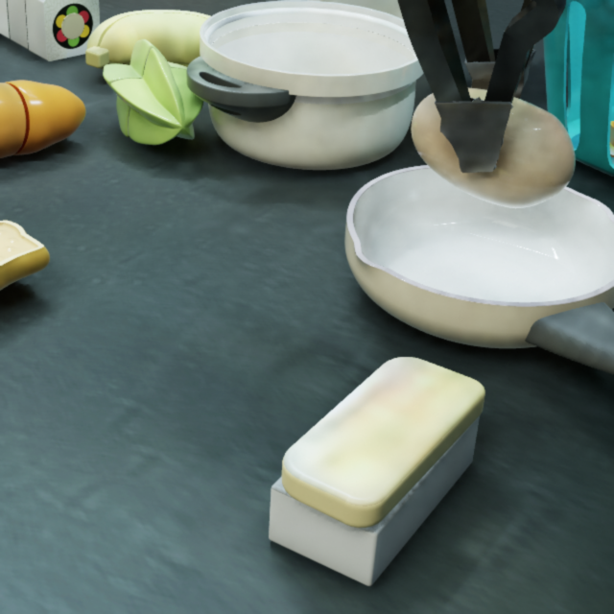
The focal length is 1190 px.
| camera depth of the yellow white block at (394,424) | 14 inches |
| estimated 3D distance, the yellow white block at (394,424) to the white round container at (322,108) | 10 inches |
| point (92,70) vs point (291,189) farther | point (92,70) |
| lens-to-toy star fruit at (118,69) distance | 24 inches |
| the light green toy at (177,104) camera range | 23 inches |
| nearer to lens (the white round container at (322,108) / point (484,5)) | point (484,5) |
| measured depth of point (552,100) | 24 inches |
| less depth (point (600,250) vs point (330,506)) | point (330,506) |
